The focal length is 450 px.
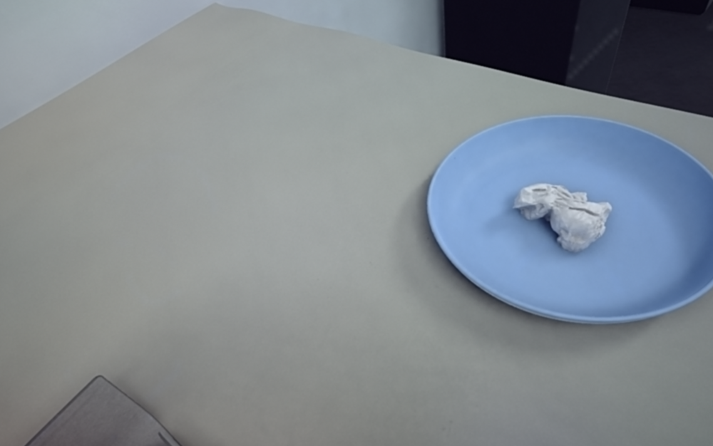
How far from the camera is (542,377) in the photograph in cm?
27.9

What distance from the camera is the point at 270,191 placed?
430 mm

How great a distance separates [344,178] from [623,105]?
10.37 inches

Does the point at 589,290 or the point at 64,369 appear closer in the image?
the point at 589,290

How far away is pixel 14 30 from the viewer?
22.54 inches

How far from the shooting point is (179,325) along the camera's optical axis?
0.346m

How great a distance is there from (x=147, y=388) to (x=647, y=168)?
0.405 metres

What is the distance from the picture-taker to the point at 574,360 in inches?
11.13

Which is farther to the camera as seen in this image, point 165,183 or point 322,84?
point 322,84

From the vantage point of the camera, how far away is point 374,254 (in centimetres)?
36.1

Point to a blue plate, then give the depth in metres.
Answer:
[673,229], 0.326 metres

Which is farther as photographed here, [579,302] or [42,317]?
[42,317]

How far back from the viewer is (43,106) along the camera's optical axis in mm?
629

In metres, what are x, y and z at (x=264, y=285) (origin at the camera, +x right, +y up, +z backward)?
(-0.073, -0.050, -0.358)

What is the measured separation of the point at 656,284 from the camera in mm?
301

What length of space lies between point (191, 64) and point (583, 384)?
61.3 centimetres

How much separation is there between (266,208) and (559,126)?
0.867 feet

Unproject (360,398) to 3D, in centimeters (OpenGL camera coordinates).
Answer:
(0.2, -11.0, -28.8)
